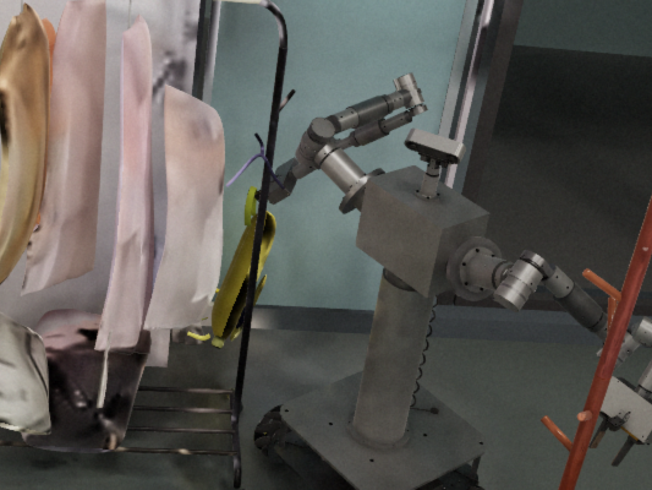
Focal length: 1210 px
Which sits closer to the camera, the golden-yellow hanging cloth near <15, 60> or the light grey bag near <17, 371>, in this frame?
golden-yellow hanging cloth
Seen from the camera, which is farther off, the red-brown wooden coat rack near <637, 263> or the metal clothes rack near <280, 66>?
metal clothes rack
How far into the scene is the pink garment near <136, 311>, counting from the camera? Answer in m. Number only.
3.47
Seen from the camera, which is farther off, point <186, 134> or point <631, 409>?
point <186, 134>
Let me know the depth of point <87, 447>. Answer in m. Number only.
3.58
